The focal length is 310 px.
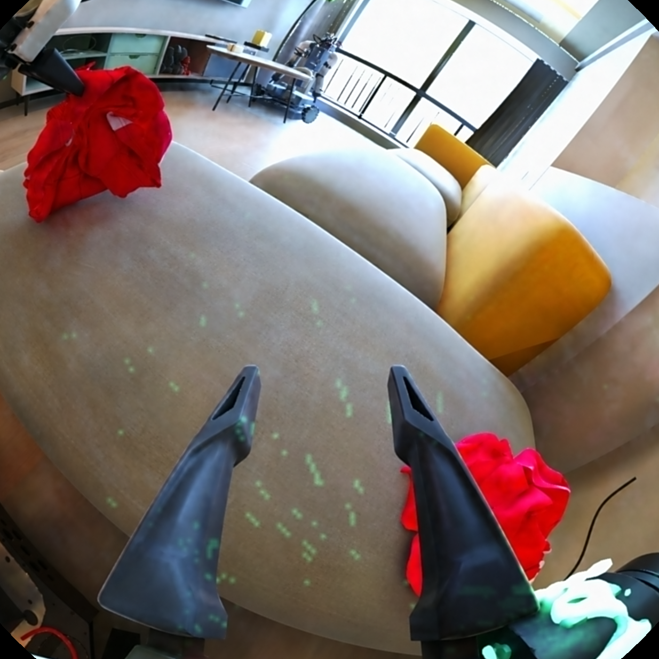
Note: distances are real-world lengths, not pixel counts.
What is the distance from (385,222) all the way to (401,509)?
63.2 cm

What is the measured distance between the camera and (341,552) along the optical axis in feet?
0.707

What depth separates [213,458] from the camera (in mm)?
62

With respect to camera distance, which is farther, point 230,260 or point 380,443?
point 230,260

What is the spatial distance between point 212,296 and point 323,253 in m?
0.200

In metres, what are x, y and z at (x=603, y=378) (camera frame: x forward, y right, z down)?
(0.454, 0.578, 0.105)

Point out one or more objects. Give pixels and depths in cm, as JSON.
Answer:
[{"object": "red cloth", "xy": [104, 129], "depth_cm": 21.2}]

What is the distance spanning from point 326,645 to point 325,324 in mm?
632

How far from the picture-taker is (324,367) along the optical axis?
305mm

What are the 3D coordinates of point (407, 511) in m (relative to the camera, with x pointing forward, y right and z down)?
(0.253, 0.076, 0.177)

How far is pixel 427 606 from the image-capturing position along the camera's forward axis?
1.45 inches

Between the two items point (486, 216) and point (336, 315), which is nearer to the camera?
point (336, 315)

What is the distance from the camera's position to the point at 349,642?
193mm

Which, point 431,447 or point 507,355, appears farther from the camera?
point 507,355

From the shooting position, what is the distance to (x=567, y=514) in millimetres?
525

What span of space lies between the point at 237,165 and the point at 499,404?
143.7 centimetres

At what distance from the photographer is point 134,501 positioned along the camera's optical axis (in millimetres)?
182

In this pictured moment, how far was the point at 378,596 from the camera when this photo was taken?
8.14 inches
